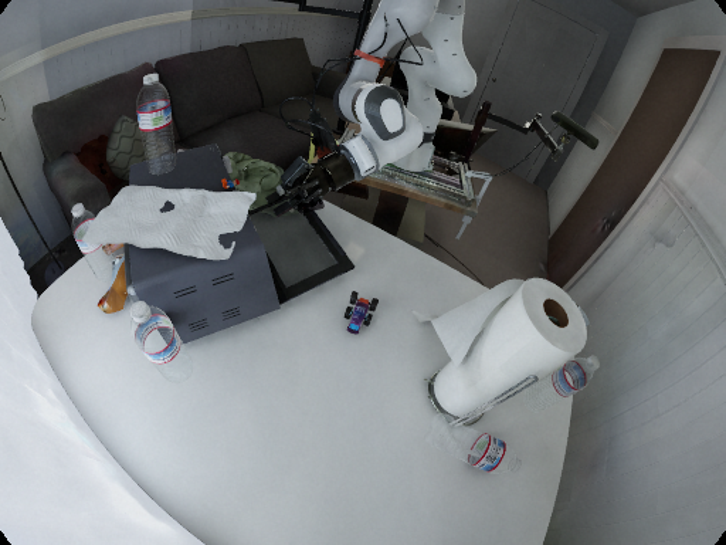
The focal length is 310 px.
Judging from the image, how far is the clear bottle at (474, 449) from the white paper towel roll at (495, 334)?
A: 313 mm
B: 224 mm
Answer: B
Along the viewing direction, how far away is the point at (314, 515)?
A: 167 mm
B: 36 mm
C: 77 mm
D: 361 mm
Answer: D
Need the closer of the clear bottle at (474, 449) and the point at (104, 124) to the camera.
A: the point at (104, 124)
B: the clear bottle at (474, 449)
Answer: B
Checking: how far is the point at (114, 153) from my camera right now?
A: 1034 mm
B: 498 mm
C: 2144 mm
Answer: A
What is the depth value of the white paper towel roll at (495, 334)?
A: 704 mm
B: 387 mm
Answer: B
